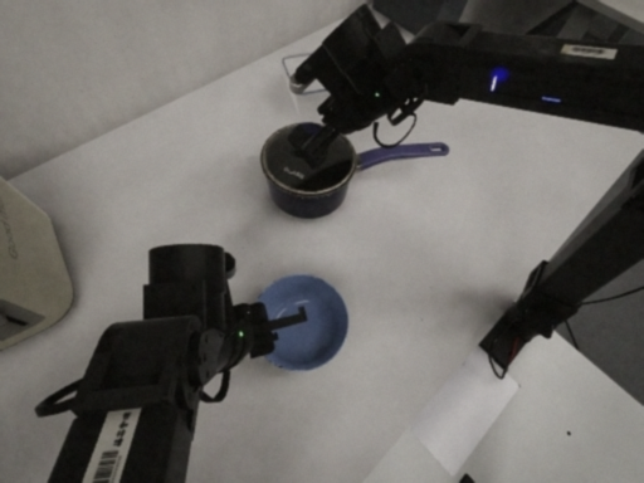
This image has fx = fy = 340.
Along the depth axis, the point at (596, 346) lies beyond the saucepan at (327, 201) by 28.9 inches.
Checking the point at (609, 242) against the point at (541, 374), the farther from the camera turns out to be the point at (541, 374).
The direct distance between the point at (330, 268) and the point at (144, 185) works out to 15.8 inches.
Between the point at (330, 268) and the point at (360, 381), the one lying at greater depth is the point at (330, 268).
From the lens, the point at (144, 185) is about 26.4 inches away.
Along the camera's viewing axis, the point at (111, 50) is 24.7 inches out.
